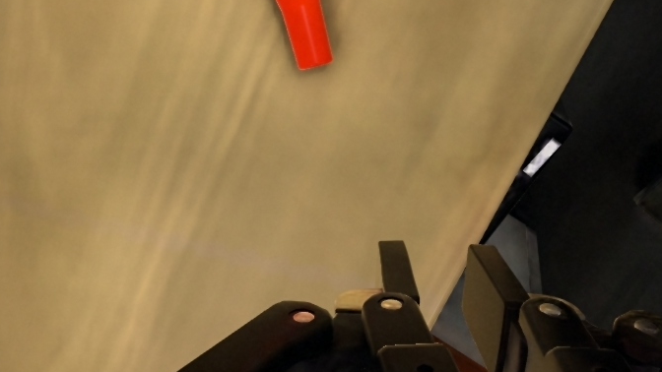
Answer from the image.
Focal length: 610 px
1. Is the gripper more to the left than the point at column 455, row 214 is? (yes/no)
yes
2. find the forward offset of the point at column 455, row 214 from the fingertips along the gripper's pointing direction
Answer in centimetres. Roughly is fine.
4 centimetres or so.
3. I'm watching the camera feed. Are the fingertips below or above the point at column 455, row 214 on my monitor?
The fingertips appear below the point at column 455, row 214 in the picture.
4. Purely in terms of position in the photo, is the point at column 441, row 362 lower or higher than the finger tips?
In the photo, the point at column 441, row 362 appears lower than the finger tips.
